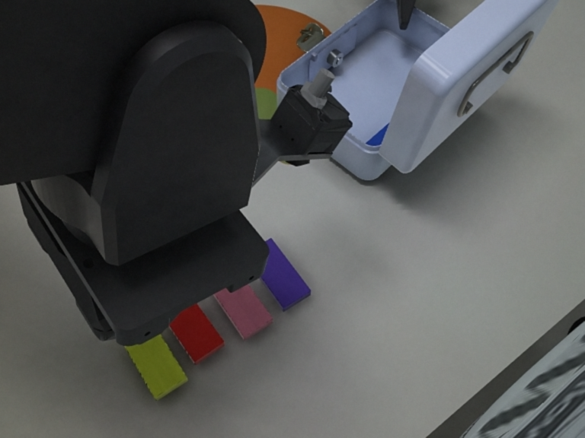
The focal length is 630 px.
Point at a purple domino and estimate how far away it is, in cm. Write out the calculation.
Location: (281, 274)
Opposite edges: (264, 285), (291, 265)
Span in the image = √((291 − 264)² + (285 − 265)²) = 34 px
True span ≈ 2.1 cm
Distance from the camera = focal length × true span / span in the image = 630 × 2.1 / 34 = 38.9 cm
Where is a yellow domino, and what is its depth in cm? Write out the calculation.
Location: (157, 369)
Opposite edges: (140, 373), (172, 354)
Span in the image = √((172 − 140)² + (373 − 354)²) = 37 px
True span ≈ 2.0 cm
Distance from the camera = focal length × true span / span in the image = 630 × 2.0 / 37 = 34.1 cm
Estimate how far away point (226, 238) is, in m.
0.241
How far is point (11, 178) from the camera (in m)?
0.159
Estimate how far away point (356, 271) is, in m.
0.395
